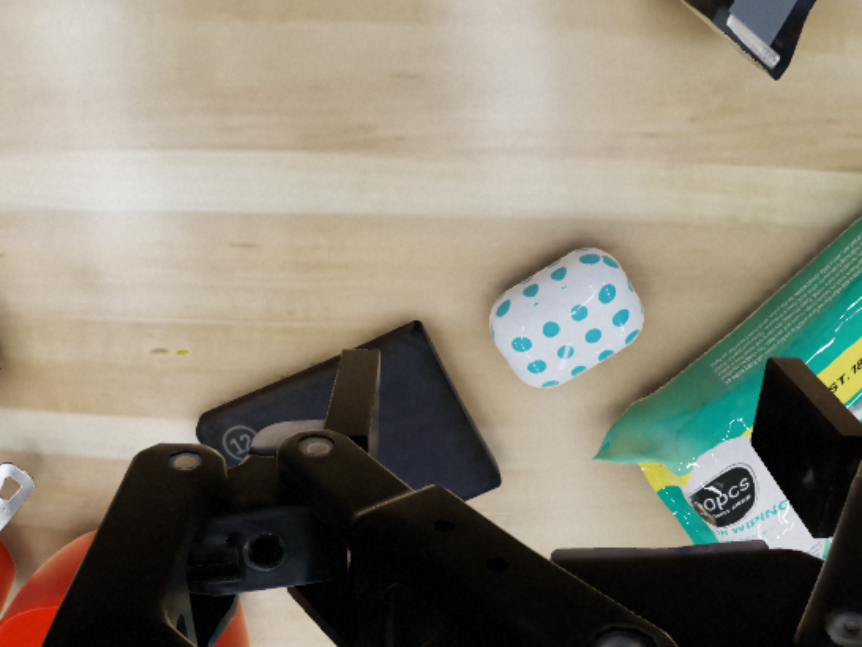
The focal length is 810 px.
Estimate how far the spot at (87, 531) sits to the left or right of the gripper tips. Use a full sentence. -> The TCP must translate sideways to align with the spot at (87, 531), by 214 mm to the left.
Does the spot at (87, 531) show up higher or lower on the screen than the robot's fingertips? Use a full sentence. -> In the image, the spot at (87, 531) appears lower than the robot's fingertips.
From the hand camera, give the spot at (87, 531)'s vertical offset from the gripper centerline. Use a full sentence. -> In the eye-in-hand camera, the up/down gap between the gripper's aim and the spot at (87, 531) is 182 mm down.
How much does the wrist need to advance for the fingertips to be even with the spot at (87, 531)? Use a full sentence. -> The approach depth from the fingertips to the spot at (87, 531) is about 181 mm.
